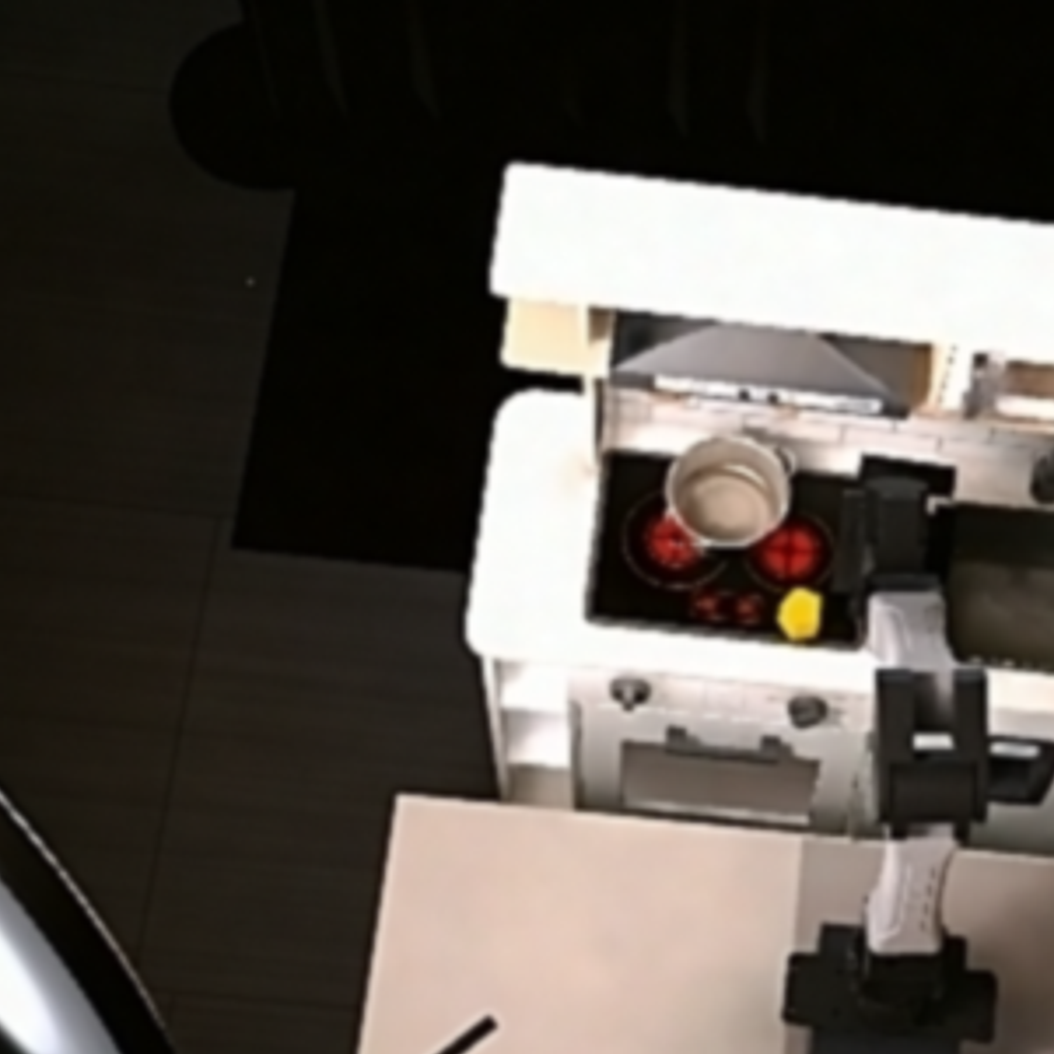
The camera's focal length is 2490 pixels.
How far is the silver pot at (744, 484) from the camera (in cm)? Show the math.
Real size: about 12.7 cm
Edge pixels: (713, 559), (738, 437)
Apparent size = sqrt((738 - 713)^2 + (559 - 437)^2) = 125 px
Distance from the camera = focal length * real size / apparent size = 2490 * 12.7 / 125 = 253.0 cm
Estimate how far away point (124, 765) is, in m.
2.932
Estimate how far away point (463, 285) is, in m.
3.194
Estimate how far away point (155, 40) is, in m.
3.286
